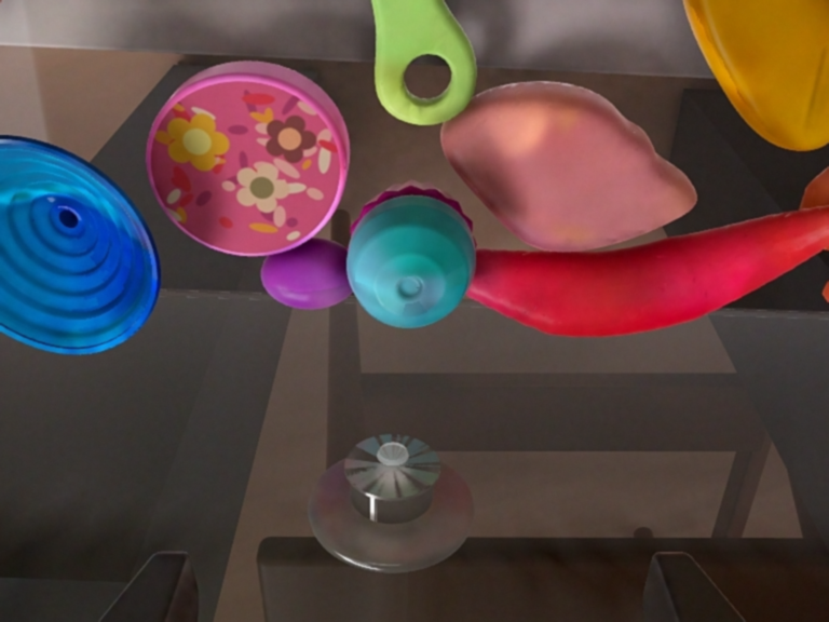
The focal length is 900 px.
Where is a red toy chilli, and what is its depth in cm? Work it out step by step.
Pixel: (606, 282)
Edge pixels: (477, 300), (807, 260)
Size in the image = sqrt((807 - 477)^2 + (300 - 260)^2) = 332 px
True size: about 8.1 cm
Distance from the camera = focal length * true size / size in the image = 900 * 8.1 / 332 = 22.0 cm
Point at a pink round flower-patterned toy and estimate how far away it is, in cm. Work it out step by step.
Pixel: (264, 187)
Edge pixels: (149, 138), (346, 177)
Size in the image = sqrt((346 - 149)^2 + (177 - 138)^2) = 201 px
True size: about 4.7 cm
Distance from the camera = focal length * true size / size in the image = 900 * 4.7 / 201 = 21.0 cm
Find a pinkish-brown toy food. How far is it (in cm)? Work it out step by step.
Pixel: (535, 160)
Edge pixels: (489, 89), (630, 238)
Size in the image = sqrt((630 - 489)^2 + (238 - 89)^2) = 205 px
True size: about 5.1 cm
Distance from the camera = focal length * true size / size in the image = 900 * 5.1 / 205 = 22.4 cm
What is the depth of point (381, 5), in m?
0.20
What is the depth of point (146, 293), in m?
0.22
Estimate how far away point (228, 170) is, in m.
0.22
